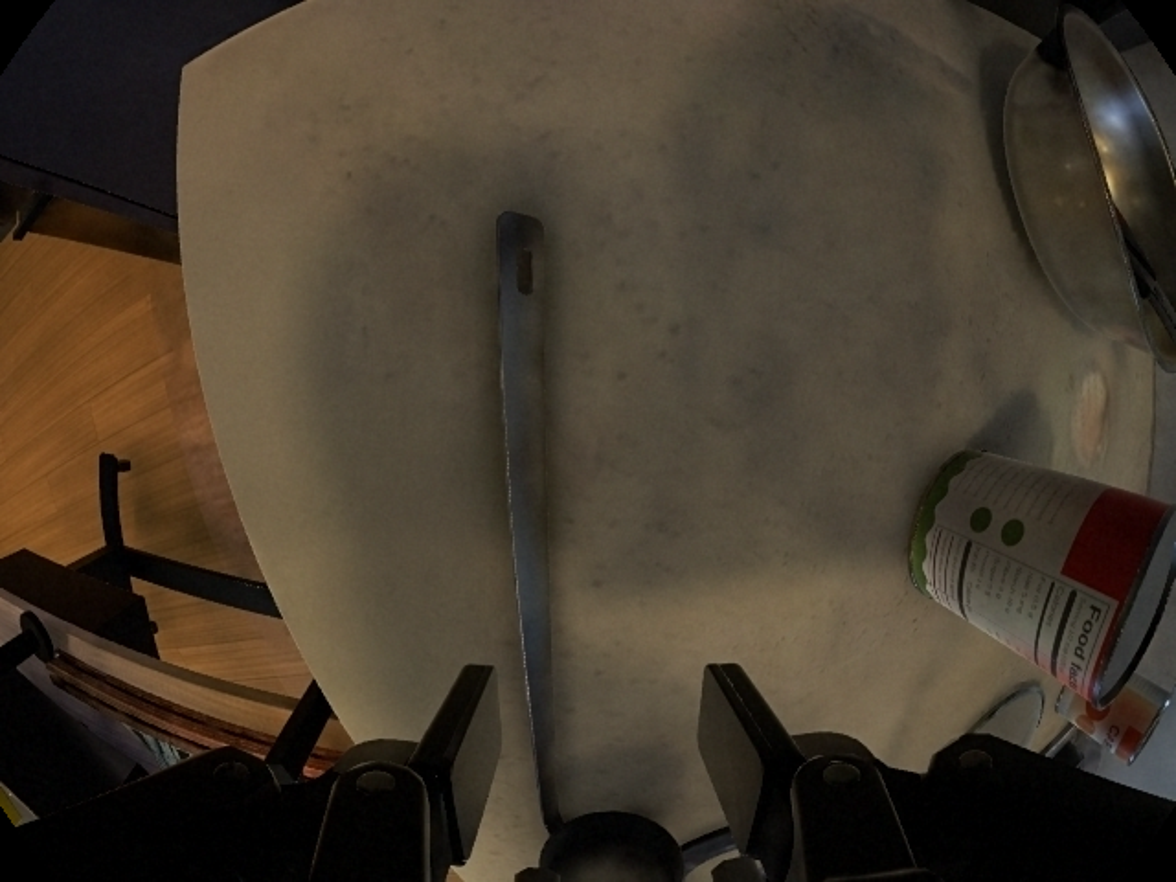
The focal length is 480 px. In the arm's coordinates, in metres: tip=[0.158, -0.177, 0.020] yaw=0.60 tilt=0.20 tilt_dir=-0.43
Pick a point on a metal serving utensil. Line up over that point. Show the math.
Metal serving utensil: at (614, 859)
Where the gripper would land: (574, 567)
Gap right in the picture ≈ 0.016 m
Gap up in the picture ≈ -0.163 m
Picture right, in the arm's axes = (cos(yaw), sin(yaw)) = (cos(0.60), sin(0.60)) = (0.825, 0.565)
Picture up, in the arm's axes = (-sin(yaw), cos(yaw)) = (-0.565, 0.825)
Move = gap right · picture right + gap up · picture up = 0.016 · (0.825, 0.565) + (-0.163) · (-0.565, 0.825) = (0.105, -0.125) m
Goal = tip + move = (0.158, -0.177) + (0.105, -0.125) = (0.263, -0.302) m
Distance to move = √(0.105² + (-0.125)²) = 0.163 m
Lined up already (within 0.02 m)? 0.163 ≥ 0.02, so no
